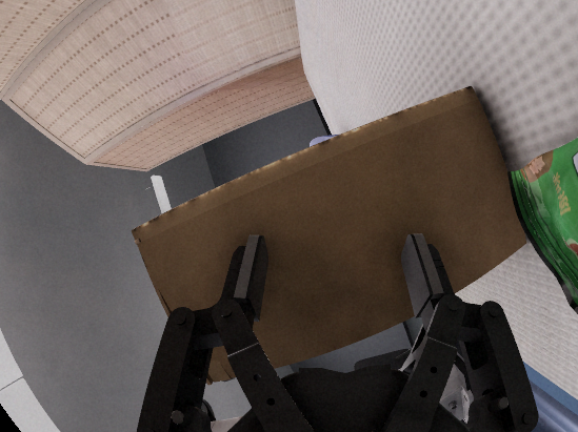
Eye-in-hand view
From the wrist camera view, is point (505,233) on the gripper's left side?

Nope.

By how much, and which way, is point (459,33) off to the side of the gripper in inches?

3.4 in to the right.

Is point (556,61) less than 14 in from the gripper's fingertips?

Yep.

Give the along-axis distance from the fingertip plane to point (459,33). (in inches)

~3.4 in.

